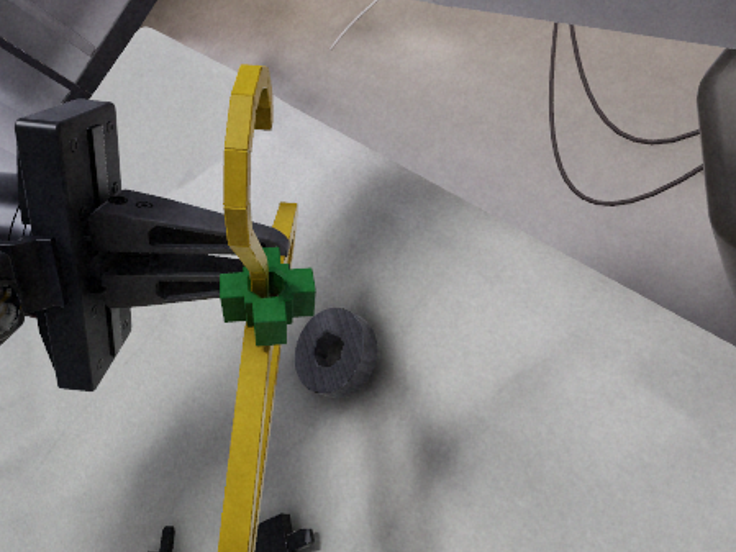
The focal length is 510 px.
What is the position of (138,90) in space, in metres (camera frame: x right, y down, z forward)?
(-0.345, -0.270, 0.689)

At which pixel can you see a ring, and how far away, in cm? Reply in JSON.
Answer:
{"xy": [358, 371], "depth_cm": 27.8}

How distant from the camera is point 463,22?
0.964m

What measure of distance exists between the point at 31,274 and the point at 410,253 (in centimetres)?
20.1

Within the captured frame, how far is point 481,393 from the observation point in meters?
0.255

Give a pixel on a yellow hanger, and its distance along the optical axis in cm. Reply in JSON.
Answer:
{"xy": [254, 398], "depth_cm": 15.8}

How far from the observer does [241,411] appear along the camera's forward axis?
15.7cm

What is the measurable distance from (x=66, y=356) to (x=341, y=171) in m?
0.233

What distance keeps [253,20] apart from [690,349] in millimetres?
1571

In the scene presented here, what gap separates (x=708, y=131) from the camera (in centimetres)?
39.2

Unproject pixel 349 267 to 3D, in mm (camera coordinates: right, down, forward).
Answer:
(-18, -6, 330)

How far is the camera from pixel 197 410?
0.354 metres

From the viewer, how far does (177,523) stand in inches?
12.79

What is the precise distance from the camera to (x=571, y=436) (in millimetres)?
229

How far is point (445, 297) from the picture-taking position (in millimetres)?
285

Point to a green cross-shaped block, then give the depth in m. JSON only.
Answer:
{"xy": [302, 287], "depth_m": 0.160}

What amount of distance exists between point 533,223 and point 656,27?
0.592 meters
